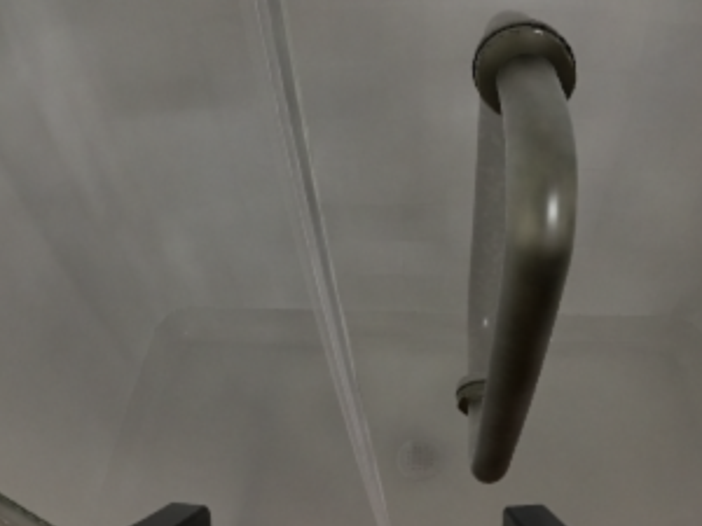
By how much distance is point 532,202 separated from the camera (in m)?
0.127

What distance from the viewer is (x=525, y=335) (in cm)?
15.3

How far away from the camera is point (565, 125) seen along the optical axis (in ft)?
0.417

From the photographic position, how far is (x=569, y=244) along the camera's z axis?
131 millimetres

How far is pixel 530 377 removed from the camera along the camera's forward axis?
170 millimetres

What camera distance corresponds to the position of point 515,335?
6.08 inches

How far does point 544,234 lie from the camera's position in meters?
0.128

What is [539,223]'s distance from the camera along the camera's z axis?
127mm

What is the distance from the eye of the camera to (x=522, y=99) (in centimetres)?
13.2
